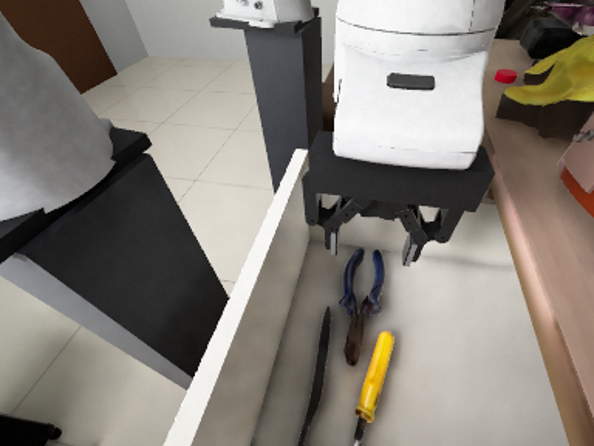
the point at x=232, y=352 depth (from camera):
20.9 centimetres
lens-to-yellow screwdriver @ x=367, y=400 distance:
27.9 centimetres
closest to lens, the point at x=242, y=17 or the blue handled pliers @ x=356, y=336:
the blue handled pliers @ x=356, y=336
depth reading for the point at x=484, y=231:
34.3 centimetres
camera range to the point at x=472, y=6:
11.5 centimetres
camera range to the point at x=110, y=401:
100.4 centimetres
